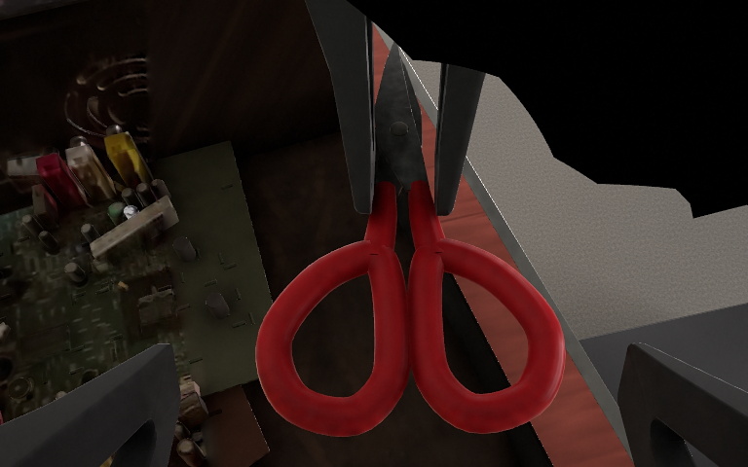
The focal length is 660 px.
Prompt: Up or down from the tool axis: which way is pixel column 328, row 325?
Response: down

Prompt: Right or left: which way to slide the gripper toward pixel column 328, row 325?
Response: left

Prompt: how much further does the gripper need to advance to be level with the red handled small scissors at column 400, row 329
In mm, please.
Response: 14

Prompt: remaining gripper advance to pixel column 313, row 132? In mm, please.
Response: 273

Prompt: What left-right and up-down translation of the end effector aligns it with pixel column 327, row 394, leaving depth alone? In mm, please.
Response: left 27; down 126

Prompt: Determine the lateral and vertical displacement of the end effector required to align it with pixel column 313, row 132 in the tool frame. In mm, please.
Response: left 41; down 44

